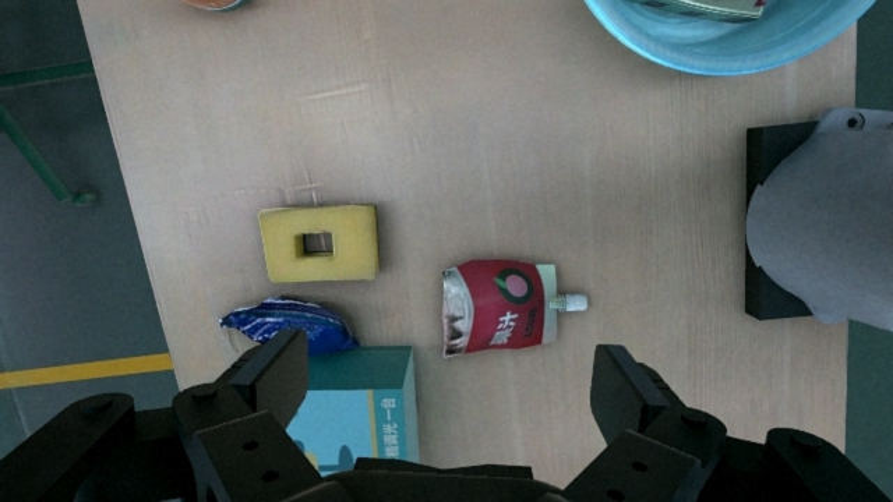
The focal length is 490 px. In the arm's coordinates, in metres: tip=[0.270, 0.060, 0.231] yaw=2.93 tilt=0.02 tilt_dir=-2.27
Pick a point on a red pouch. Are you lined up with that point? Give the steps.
Red pouch: pixel (479, 290)
Where the gripper would land: (453, 222)
Offset right in the picture ≈ 0.026 m
Offset up in the picture ≈ -0.058 m
Picture right, in the arm's axes = (cos(yaw), sin(yaw)) = (cos(2.93), sin(2.93)) = (-0.978, 0.210)
Picture up, in the arm's axes = (-sin(yaw), cos(yaw)) = (-0.210, -0.978)
Move = offset right × picture right + offset up × picture up = 0.026 × (-0.978, 0.210) + (-0.058) × (-0.210, -0.978) = (-0.013, 0.062) m
New position = tip + move = (0.270, 0.060) + (-0.013, 0.062) = (0.257, 0.122) m
Distance to move = √((-0.013)² + 0.062²) = 0.063 m
Lined up (within 0.02 m)? 0.063 ≥ 0.02, so no
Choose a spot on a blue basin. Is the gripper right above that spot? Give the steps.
Blue basin: pixel (793, 27)
Where the gripper would land: (453, 222)
Offset right in the picture ≈ 0.236 m
Offset up in the picture ≈ 0.162 m
Picture right, in the arm's axes = (cos(yaw), sin(yaw)) = (cos(2.93), sin(2.93)) = (-0.978, 0.210)
Picture up, in the arm's axes = (-sin(yaw), cos(yaw)) = (-0.210, -0.978)
Move = offset right × picture right + offset up × picture up = 0.236 × (-0.978, 0.210) + 0.162 × (-0.210, -0.978) = (-0.265, -0.109) m
New position = tip + move = (0.270, 0.060) + (-0.265, -0.109) = (0.005, -0.049) m
Distance to move = √((-0.265)² + (-0.109)²) = 0.287 m
Lined up (within 0.02 m)? 0.287 ≥ 0.02, so no
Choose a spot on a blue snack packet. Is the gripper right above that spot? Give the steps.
Blue snack packet: pixel (258, 326)
Where the gripper would land: (453, 222)
Offset right in the picture ≈ -0.174 m
Offset up in the picture ≈ -0.102 m
Picture right, in the arm's axes = (cos(yaw), sin(yaw)) = (cos(2.93), sin(2.93)) = (-0.978, 0.210)
Picture up, in the arm's axes = (-sin(yaw), cos(yaw)) = (-0.210, -0.978)
Move = offset right × picture right + offset up × picture up = -0.174 × (-0.978, 0.210) + (-0.102) × (-0.210, -0.978) = (0.192, 0.063) m
New position = tip + move = (0.270, 0.060) + (0.192, 0.063) = (0.462, 0.123) m
Distance to move = √(0.192² + 0.063²) = 0.202 m
Lined up (within 0.02 m)? 0.202 ≥ 0.02, so no
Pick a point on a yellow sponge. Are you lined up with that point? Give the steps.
Yellow sponge: pixel (286, 223)
Where the gripper would land: (453, 222)
Offset right in the picture ≈ -0.145 m
Offset up in the picture ≈ -0.005 m
Picture right, in the arm's axes = (cos(yaw), sin(yaw)) = (cos(2.93), sin(2.93)) = (-0.978, 0.210)
Picture up, in the arm's axes = (-sin(yaw), cos(yaw)) = (-0.210, -0.978)
Move = offset right × picture right + offset up × picture up = -0.145 × (-0.978, 0.210) + (-0.005) × (-0.210, -0.978) = (0.143, -0.026) m
New position = tip + move = (0.270, 0.060) + (0.143, -0.026) = (0.413, 0.034) m
Distance to move = √(0.143² + (-0.026)²) = 0.145 m
Lined up (within 0.02 m)? 0.145 ≥ 0.02, so no
